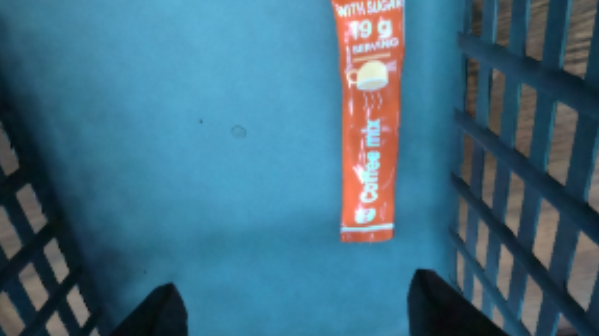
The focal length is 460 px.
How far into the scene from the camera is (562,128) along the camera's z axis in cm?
28.3

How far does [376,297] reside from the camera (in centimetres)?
30.8

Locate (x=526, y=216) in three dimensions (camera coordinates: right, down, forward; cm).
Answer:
(8.9, 1.9, 18.0)

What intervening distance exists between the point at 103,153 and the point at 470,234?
0.681 ft

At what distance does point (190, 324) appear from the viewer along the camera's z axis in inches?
12.56

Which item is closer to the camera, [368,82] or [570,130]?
[368,82]

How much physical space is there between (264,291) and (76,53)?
183mm

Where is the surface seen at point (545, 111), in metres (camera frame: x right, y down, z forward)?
(0.083, -0.018, 0.160)

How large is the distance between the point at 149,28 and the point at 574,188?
198mm

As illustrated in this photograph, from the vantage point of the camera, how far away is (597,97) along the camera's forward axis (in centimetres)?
13.2

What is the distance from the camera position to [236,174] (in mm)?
266

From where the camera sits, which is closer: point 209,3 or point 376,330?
point 209,3

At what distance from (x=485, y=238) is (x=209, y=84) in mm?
213

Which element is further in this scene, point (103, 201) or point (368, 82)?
point (103, 201)

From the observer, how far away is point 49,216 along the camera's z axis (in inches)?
10.02

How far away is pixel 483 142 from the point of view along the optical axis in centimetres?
20.8

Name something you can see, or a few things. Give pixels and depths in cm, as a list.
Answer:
- red coffee sachet (366,184): 25.5 cm

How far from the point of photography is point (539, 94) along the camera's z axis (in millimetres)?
162
